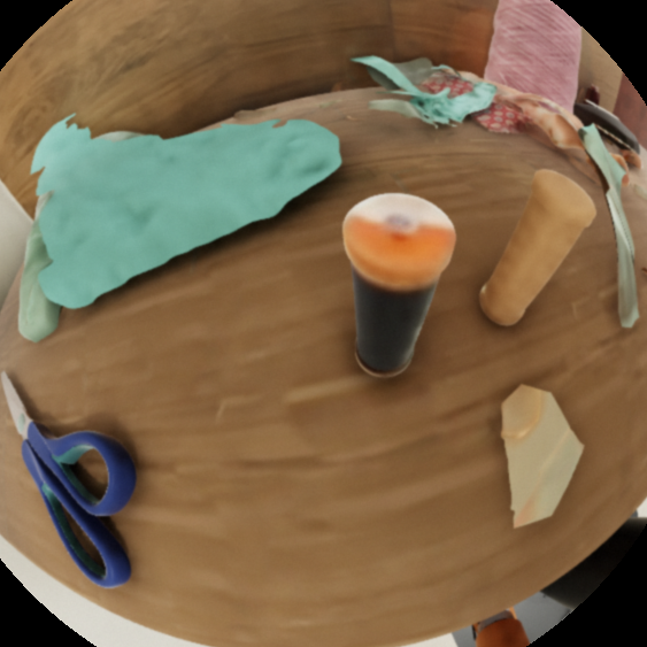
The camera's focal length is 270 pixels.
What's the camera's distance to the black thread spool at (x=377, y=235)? 4.4 cm
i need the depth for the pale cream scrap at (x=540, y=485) 6.1 cm
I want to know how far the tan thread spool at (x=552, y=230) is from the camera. 5.1 cm
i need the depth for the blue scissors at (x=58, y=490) 6.5 cm
